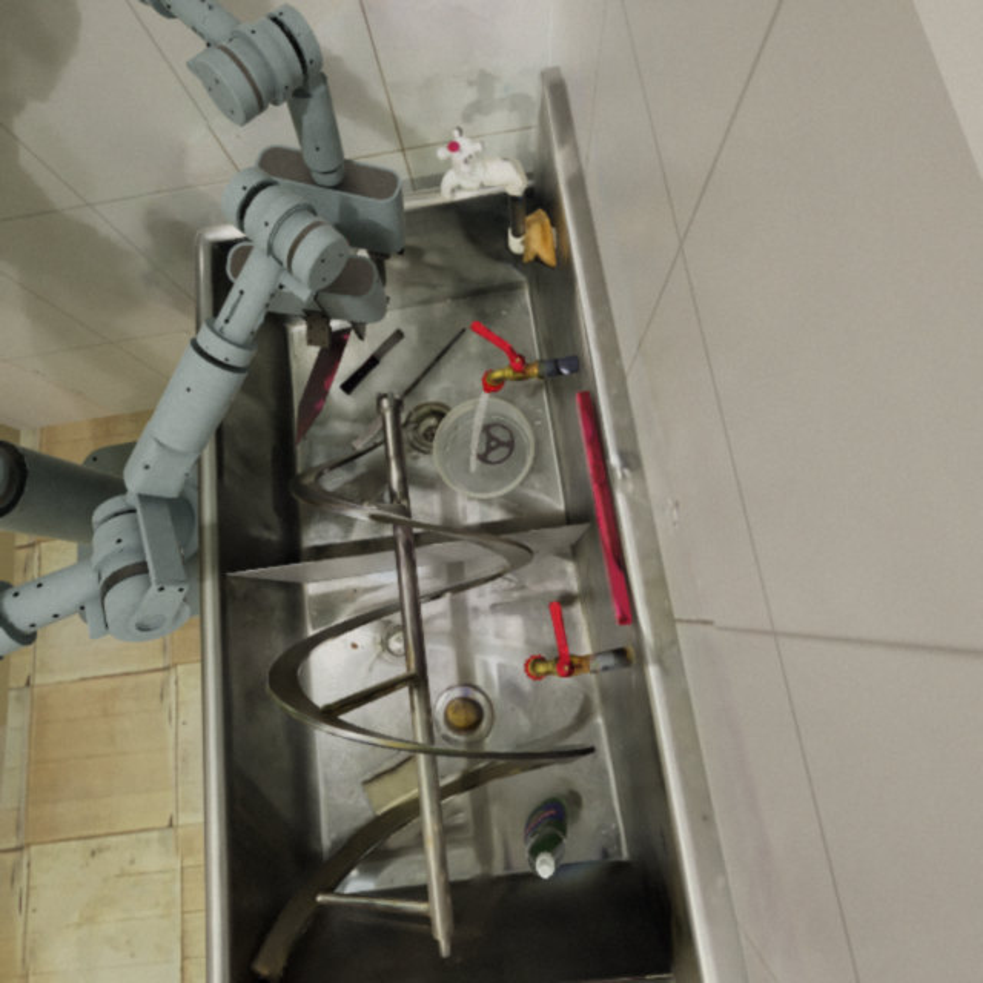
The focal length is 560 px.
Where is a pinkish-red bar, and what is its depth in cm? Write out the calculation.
Pixel: (585, 412)
Edges: (581, 391), (623, 624)
Span in pixels = √((623 - 581)² + (624 - 391)²) = 237 px
Physical span ≈ 30.2 cm
Distance = focal length × physical span / span in pixels = 560 × 30.2 / 237 = 71.4 cm
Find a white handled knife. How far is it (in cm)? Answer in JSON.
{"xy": [320, 375], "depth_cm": 74.9}
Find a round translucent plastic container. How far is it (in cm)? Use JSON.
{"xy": [447, 440], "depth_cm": 128.2}
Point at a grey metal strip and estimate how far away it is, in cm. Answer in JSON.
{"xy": [386, 559], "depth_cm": 102.6}
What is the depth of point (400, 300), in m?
1.334
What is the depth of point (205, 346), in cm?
48.4
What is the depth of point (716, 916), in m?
0.588
